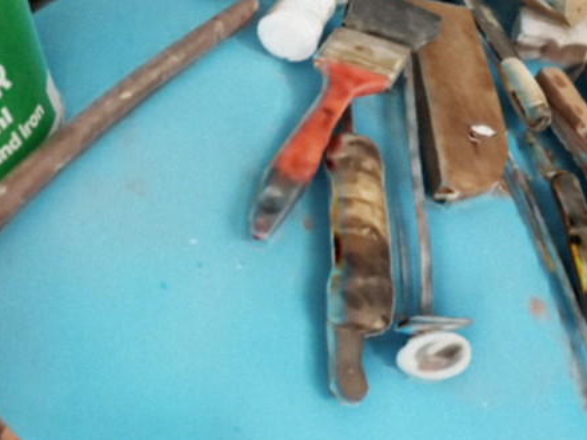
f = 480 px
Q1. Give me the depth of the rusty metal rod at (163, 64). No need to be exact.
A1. About 11 inches.

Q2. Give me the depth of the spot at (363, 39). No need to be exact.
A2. About 11 inches.

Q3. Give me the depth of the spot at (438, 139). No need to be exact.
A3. About 10 inches.

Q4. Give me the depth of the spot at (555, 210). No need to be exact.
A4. About 11 inches.

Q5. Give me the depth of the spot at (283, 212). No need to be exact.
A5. About 9 inches.

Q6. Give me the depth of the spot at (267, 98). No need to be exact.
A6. About 11 inches.

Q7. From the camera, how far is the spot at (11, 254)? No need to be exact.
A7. About 9 inches.

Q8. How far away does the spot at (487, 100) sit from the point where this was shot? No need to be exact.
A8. About 11 inches.

